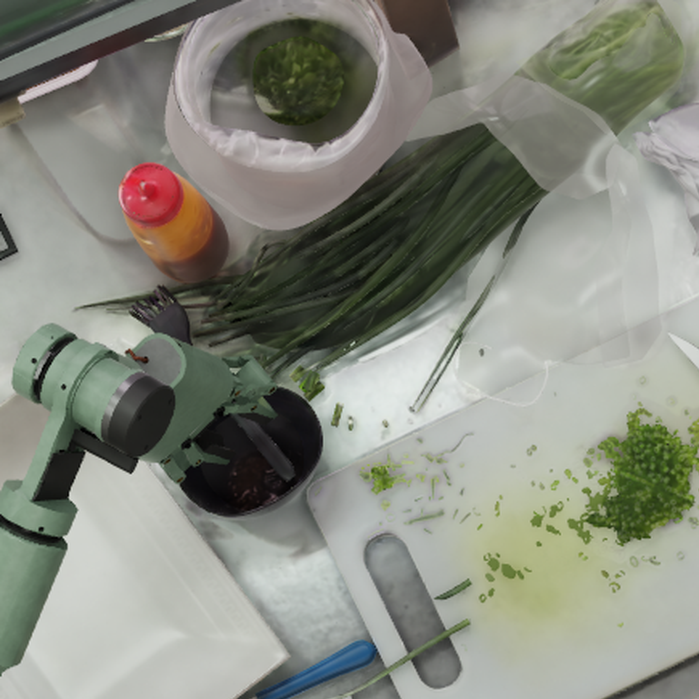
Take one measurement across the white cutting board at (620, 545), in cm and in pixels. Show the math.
Actual size ≈ 23.9 cm
Opposite edges: (543, 388), (678, 663)
Apparent size = √((678 - 543)² + (663 - 388)²) = 306 px
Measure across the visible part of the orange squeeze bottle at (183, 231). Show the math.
Actual size ≈ 6.3 cm
Opposite edges: (150, 260), (213, 207)
Apparent size = √((213 - 150)² + (260 - 207)²) = 82 px
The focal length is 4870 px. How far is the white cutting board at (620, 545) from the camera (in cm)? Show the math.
Depth = focal length × actual size / apparent size = 4870 × 23.9 / 306 = 380.4 cm
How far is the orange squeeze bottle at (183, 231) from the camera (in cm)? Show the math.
Depth = focal length × actual size / apparent size = 4870 × 6.3 / 82 = 374.2 cm
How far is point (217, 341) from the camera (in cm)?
379.9
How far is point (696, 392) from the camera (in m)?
3.771
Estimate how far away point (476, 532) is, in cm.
375.7
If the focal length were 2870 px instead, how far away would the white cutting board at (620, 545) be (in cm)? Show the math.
Depth = focal length × actual size / apparent size = 2870 × 23.9 / 306 = 224.2 cm
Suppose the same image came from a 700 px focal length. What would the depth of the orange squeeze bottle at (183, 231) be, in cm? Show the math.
Depth = focal length × actual size / apparent size = 700 × 6.3 / 82 = 53.8 cm
